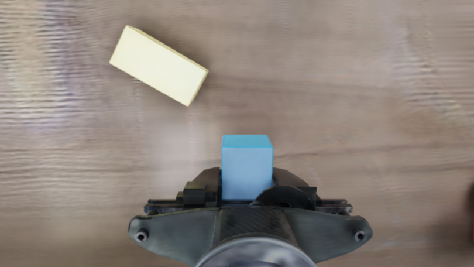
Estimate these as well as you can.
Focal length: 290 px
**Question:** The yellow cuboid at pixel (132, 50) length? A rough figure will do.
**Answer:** Physically, the yellow cuboid at pixel (132, 50) is about 6 cm in length.

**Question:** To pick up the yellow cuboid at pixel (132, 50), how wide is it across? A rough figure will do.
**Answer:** The yellow cuboid at pixel (132, 50) is roughly 3 cm across.

